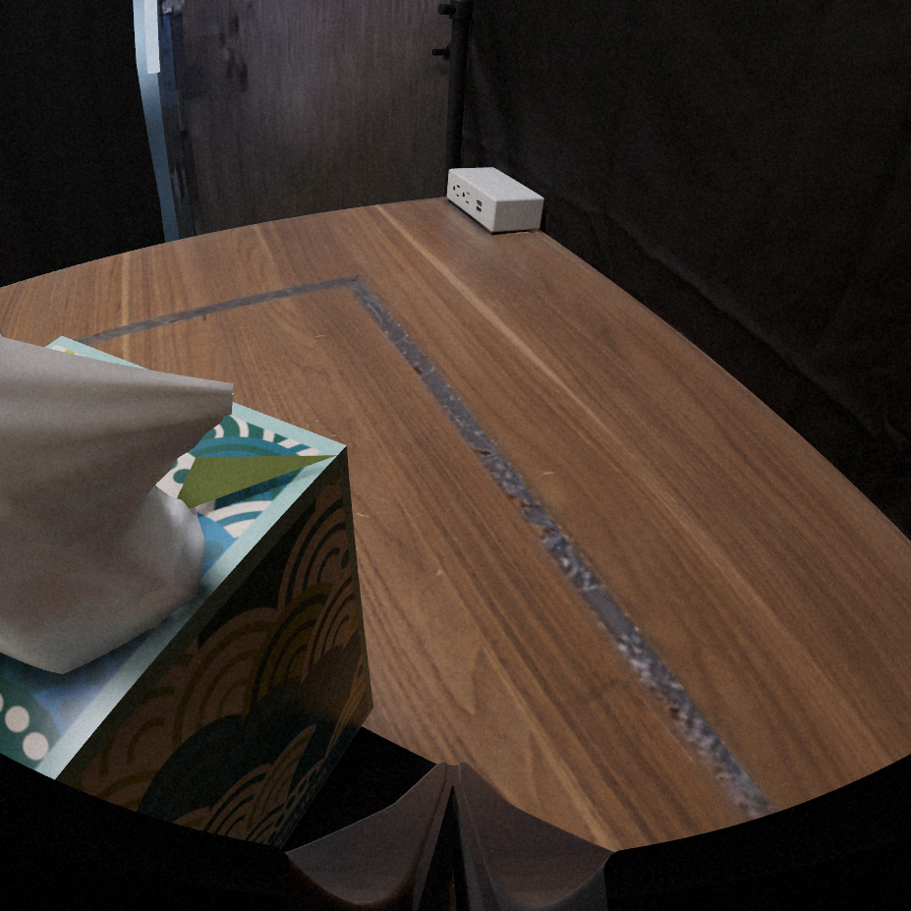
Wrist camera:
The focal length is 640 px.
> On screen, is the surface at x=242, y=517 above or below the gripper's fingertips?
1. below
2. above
2. above
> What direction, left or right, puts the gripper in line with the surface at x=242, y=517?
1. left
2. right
1. left
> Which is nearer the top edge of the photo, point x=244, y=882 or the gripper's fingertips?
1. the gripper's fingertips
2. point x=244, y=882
1. the gripper's fingertips
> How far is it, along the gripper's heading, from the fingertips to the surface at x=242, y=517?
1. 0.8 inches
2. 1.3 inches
2. 1.3 inches
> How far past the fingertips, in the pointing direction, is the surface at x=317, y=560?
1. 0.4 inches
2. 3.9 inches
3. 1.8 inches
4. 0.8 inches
3. 1.8 inches
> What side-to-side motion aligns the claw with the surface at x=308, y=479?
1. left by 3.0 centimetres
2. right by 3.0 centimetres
1. left by 3.0 centimetres
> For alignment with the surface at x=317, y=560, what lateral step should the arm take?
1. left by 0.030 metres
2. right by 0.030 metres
1. left by 0.030 metres
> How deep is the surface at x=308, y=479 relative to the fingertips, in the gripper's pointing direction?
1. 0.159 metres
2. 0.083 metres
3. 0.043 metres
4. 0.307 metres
3. 0.043 metres
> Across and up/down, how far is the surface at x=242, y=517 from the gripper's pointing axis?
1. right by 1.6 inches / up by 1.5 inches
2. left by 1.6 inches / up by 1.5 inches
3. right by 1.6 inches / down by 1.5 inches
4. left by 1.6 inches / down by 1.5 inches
2. left by 1.6 inches / up by 1.5 inches
